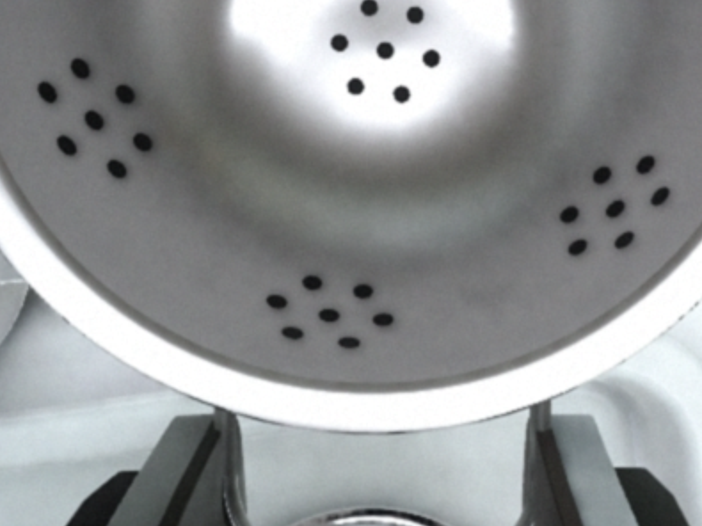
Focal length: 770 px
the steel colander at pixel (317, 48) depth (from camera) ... 5 inches.
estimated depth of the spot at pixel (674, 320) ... 3 inches.
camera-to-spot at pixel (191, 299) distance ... 4 inches.
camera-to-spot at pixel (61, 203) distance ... 4 inches.
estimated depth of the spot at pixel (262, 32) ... 5 inches.
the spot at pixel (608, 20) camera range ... 4 inches.
